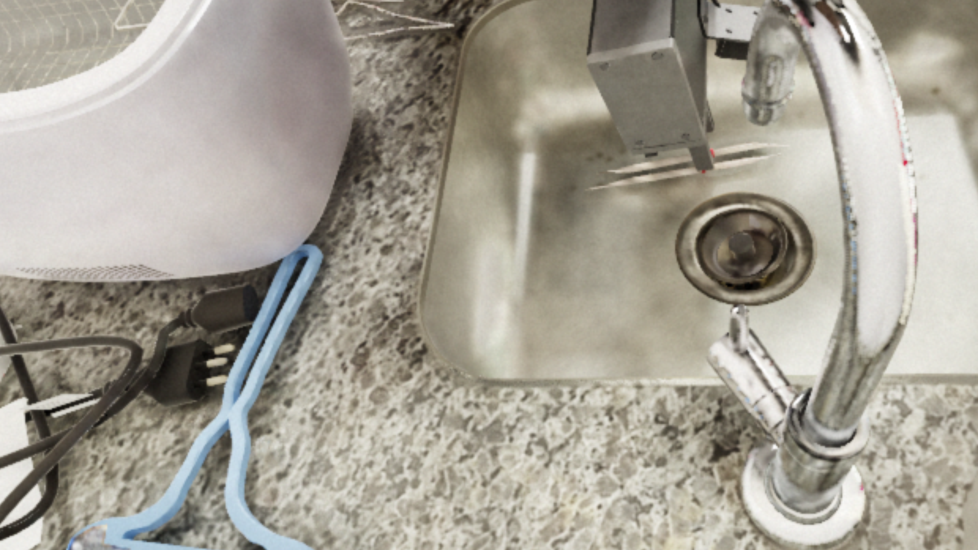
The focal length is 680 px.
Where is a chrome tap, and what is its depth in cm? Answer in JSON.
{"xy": [825, 511], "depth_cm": 27.2}
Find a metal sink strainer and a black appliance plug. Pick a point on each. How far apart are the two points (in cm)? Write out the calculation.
Metal sink strainer: pixel (731, 254), depth ≈ 50.8 cm
Black appliance plug: pixel (237, 303), depth ≈ 37.0 cm
Difference across the image ≈ 31.1 cm
Depth difference = 50.8 - 37.0 = 13.8 cm
Total distance = √(difference across the image² + depth difference²) = √(31.1² + 13.8²) = 34.0 cm
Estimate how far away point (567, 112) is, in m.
0.583
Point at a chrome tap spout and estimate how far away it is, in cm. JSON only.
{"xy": [851, 96], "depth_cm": 15.1}
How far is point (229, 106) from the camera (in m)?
0.305
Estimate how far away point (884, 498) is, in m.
0.279
